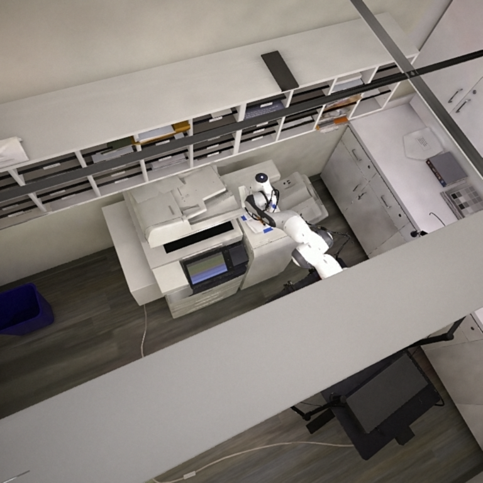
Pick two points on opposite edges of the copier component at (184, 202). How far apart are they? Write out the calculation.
Physical size ≈ 51.6 cm
Edges: (138, 219), (226, 188)
Size in the image = √((226 - 138)² + (219 - 188)²) = 93 px
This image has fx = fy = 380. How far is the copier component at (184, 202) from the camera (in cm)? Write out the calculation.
Depth = focal length · physical size / size in the image = 380 · 51.6 / 93 = 210.8 cm
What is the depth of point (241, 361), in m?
0.761
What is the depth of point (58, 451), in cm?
67.1
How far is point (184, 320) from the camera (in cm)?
307.4
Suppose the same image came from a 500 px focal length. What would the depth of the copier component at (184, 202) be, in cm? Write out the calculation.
Depth = focal length · physical size / size in the image = 500 · 51.6 / 93 = 277.4 cm
